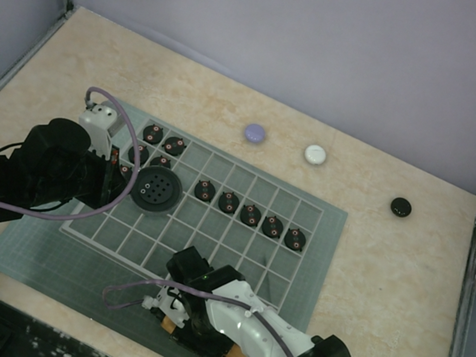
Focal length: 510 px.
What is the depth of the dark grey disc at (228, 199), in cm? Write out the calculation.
Actual size ≈ 4.7 cm
Opposite edges: (228, 213), (229, 192)
Apparent size = √((229 − 228)² + (213 − 192)²) = 21 px
Distance from the camera = focal length × actual size ÷ apparent size = 510 × 4.7 ÷ 21 = 114.1 cm
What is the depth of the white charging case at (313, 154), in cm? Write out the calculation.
Actual size ≈ 5.0 cm
Opposite edges: (304, 154), (325, 154)
Apparent size = 325 − 304 = 21 px
Distance from the camera = focal length × actual size ÷ apparent size = 510 × 5.0 ÷ 21 = 121.4 cm
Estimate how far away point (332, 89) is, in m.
1.196
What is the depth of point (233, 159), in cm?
115.5
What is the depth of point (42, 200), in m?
0.659
